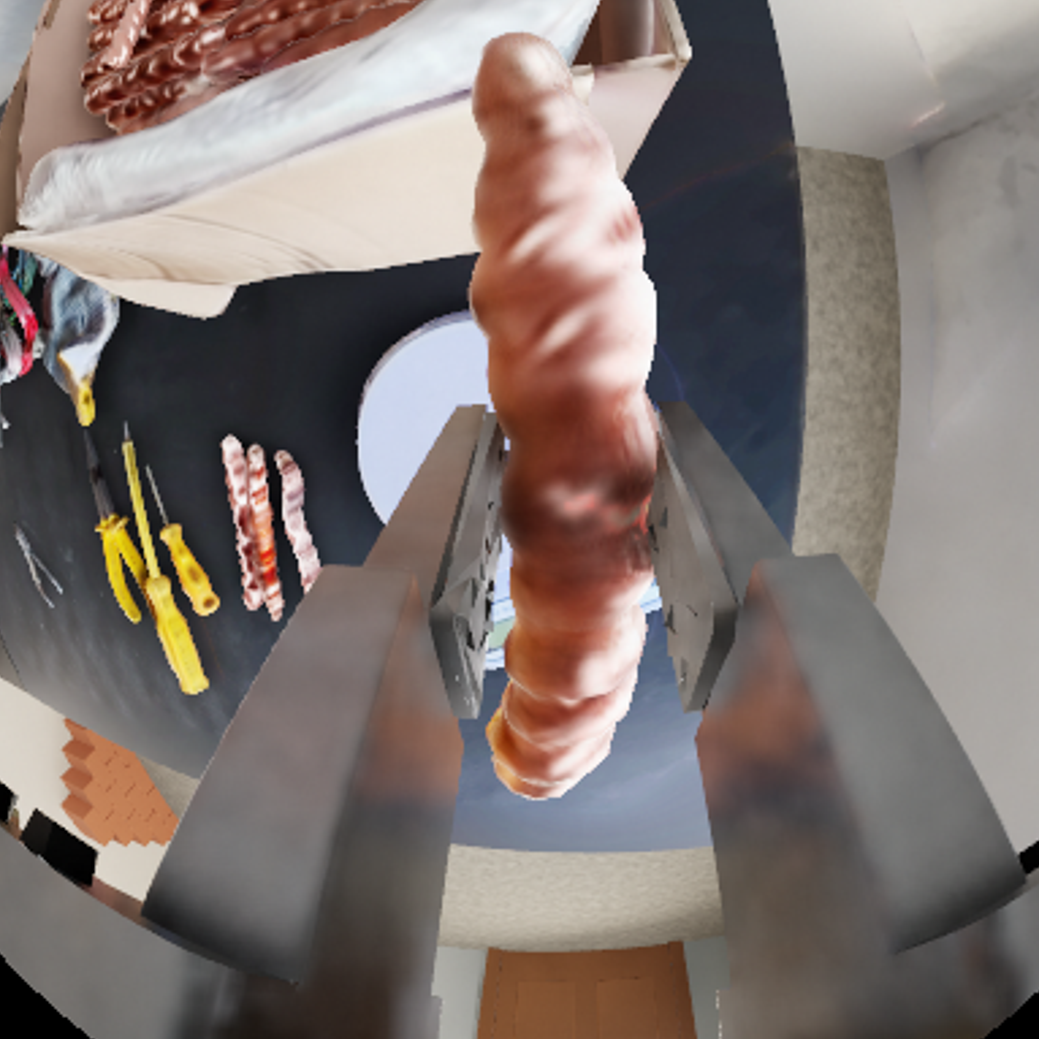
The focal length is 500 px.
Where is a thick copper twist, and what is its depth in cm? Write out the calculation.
Position in the image: (565, 535)
Edge pixels: (496, 415), (653, 412)
Size in the image = √((653 − 496)² + (415 − 412)²) = 157 px
Real size ≈ 1.8 cm
Depth = focal length × real size ÷ size in the image = 500 × 1.8 ÷ 157 = 5.7 cm
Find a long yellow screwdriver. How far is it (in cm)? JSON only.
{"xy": [169, 614], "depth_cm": 32.4}
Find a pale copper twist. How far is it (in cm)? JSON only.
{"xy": [302, 552], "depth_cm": 30.9}
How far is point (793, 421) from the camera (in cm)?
28.8
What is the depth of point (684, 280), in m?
0.272
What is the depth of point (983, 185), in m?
0.568
